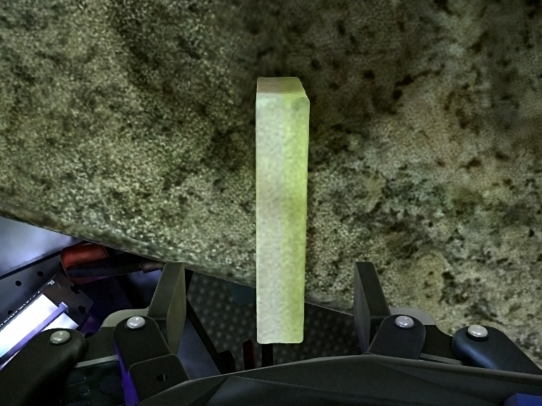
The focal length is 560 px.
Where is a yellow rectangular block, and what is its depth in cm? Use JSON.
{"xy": [274, 153], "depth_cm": 23.0}
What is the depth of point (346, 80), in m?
0.29
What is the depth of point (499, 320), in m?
0.34
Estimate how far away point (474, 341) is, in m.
0.14
